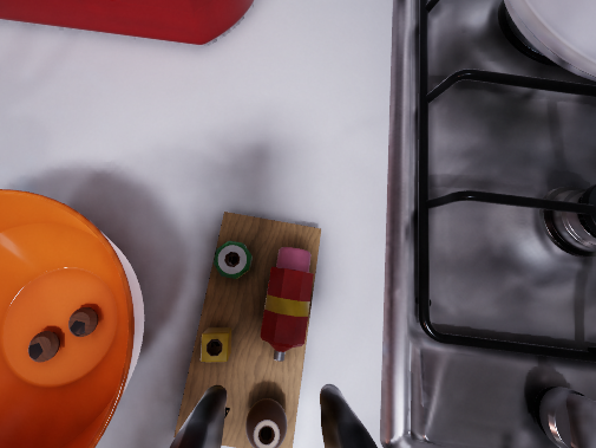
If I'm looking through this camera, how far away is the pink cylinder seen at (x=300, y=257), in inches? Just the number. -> 6.3
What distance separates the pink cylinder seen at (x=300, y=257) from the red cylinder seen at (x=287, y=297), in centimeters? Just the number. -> 2.6
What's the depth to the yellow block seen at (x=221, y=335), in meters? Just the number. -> 0.152
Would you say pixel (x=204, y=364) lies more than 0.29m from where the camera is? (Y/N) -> N
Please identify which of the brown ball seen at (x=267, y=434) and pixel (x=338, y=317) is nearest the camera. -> brown ball seen at (x=267, y=434)
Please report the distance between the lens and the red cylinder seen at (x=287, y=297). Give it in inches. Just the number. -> 5.9
